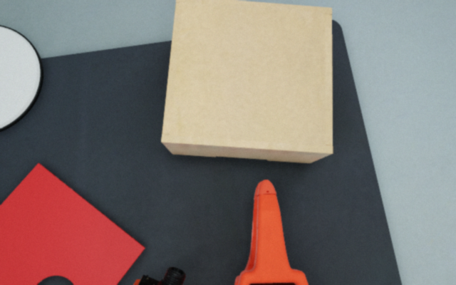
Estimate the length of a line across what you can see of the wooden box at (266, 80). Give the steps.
Actual span ≈ 12.3 cm
Opposite edges: (168, 74), (332, 85)
Apparent span = √((332 − 168)² + (85 − 74)²) = 164 px
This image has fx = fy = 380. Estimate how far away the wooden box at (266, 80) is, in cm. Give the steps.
Depth = focal length × actual span ÷ apparent span = 380 × 12.3 ÷ 164 = 28.5 cm
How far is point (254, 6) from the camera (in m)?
0.294
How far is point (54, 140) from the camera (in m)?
0.332
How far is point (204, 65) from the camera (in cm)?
28.1
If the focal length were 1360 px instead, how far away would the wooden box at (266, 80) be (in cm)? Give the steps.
Depth = focal length × actual span ÷ apparent span = 1360 × 12.3 ÷ 164 = 102.0 cm
